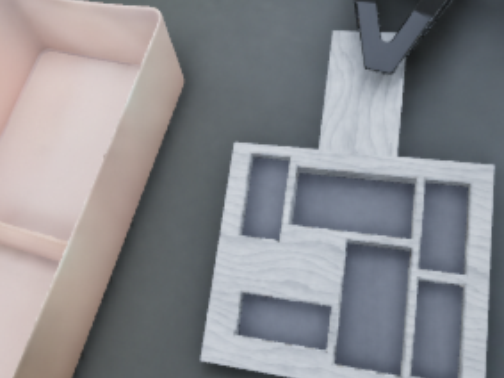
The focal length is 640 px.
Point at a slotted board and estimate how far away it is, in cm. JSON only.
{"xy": [396, 266], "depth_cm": 32.5}
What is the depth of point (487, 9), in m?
0.393
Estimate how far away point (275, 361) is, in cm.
31.3
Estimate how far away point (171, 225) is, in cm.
37.5
